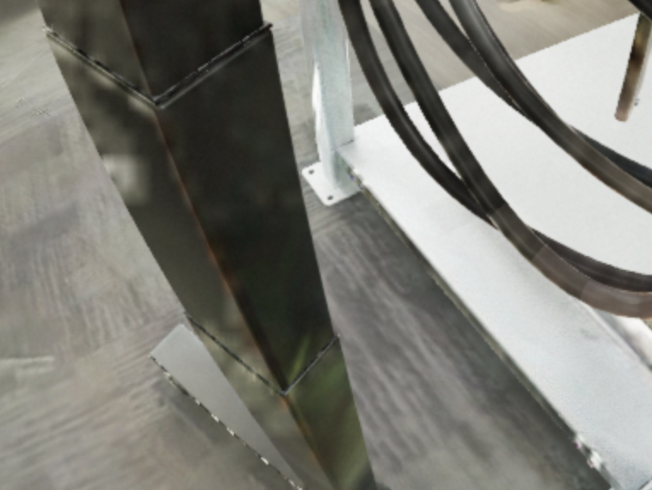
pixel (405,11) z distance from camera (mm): 1323
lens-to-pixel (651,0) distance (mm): 138
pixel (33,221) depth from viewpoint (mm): 1031
